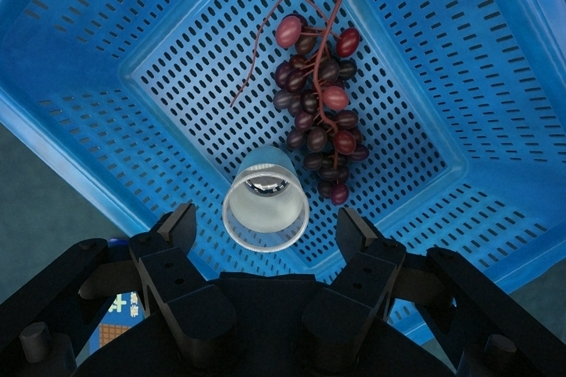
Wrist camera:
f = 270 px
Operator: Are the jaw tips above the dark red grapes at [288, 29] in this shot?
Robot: No.
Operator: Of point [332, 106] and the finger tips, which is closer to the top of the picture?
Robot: Point [332, 106] is closer to the top edge than the finger tips.
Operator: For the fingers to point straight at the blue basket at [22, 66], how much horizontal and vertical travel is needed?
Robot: Move 146mm to the left and 84mm up.
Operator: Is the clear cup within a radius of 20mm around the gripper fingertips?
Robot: no
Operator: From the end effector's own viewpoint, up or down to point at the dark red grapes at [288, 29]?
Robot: Direction: up.
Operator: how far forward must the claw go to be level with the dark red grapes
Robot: 66mm forward.
